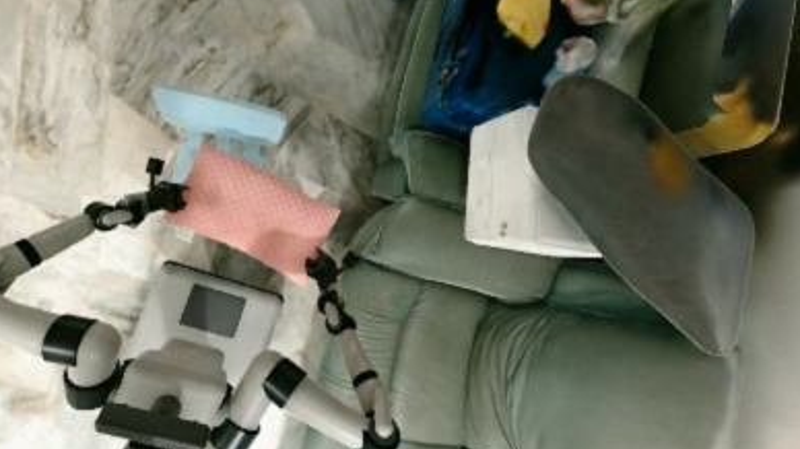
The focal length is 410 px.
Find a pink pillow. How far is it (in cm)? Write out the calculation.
Pixel: (277, 209)
Endpoints: (237, 247), (269, 174)
Apparent size = √((269 − 237)² + (247 − 174)²) = 80 px
True size ≈ 22.2 cm
Depth = focal length × true size / apparent size = 410 × 22.2 / 80 = 113.8 cm
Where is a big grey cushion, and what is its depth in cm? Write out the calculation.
Pixel: (662, 250)
Endpoints: (541, 101), (744, 299)
Apparent size = √((744 − 541)² + (299 − 101)²) = 284 px
True size ≈ 67.6 cm
Depth = focal length × true size / apparent size = 410 × 67.6 / 284 = 97.6 cm
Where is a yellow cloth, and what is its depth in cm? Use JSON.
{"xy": [535, 1], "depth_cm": 122.9}
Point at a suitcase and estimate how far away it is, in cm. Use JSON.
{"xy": [464, 95], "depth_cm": 123.1}
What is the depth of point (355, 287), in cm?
139.1
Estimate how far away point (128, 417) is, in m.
0.671
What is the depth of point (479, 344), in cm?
144.7
